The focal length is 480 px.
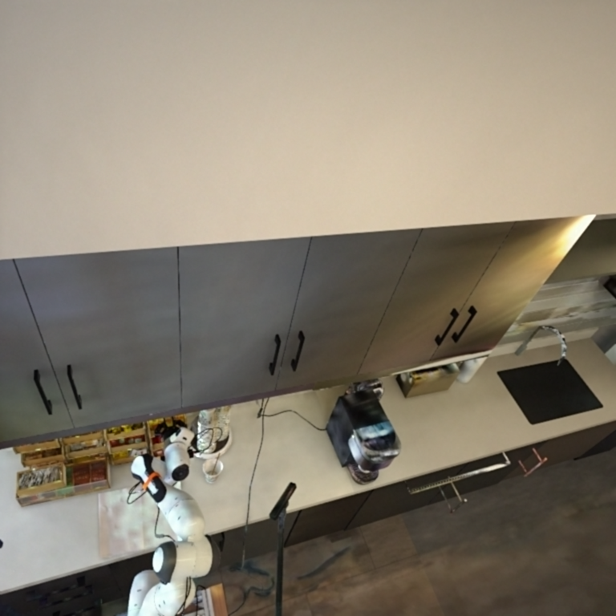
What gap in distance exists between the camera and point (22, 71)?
2.423 feet

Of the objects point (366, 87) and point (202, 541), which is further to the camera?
point (202, 541)

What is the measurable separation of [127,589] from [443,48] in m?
2.758

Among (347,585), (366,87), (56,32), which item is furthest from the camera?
(347,585)

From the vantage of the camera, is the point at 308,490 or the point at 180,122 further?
the point at 308,490

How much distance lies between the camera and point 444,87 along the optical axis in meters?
1.003

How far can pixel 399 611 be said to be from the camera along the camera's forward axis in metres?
2.825

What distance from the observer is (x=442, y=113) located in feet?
3.444

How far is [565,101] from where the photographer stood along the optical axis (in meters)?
1.138

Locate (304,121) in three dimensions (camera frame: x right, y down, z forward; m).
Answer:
(-0.007, -0.374, 0.957)

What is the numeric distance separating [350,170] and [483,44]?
0.357 metres

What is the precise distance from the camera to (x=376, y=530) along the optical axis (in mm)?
3118

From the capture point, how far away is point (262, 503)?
7.384 ft

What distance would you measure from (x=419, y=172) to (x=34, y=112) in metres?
0.814

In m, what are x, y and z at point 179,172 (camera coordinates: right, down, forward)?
(-0.257, -0.271, 0.952)

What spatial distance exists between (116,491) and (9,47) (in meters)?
1.945

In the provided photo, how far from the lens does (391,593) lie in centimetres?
288.4
